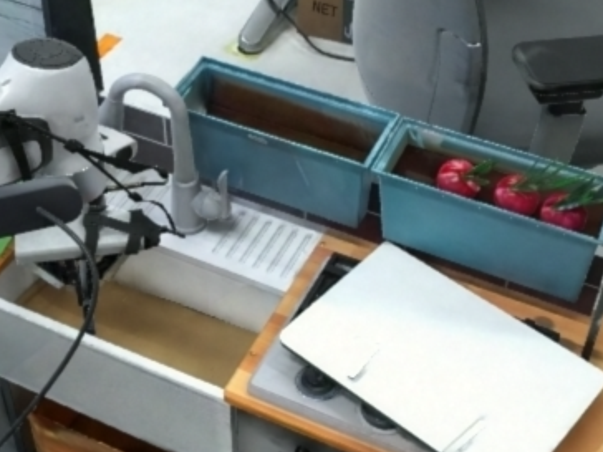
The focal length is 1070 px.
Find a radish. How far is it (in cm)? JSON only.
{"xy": [463, 182], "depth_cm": 117.0}
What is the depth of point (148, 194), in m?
1.385
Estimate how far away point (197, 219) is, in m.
1.323
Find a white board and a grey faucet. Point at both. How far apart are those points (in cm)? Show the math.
White board: pixel (461, 363), depth ≈ 113.8 cm
Grey faucet: pixel (168, 93), depth ≈ 121.0 cm
Difference in the image plane ≈ 43.2 cm
Depth difference = 121.0 − 113.8 = 7.2 cm
Distance = √(difference in the image plane² + depth difference²) = √(43.2² + 7.2²) = 43.8 cm
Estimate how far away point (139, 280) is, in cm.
138.7
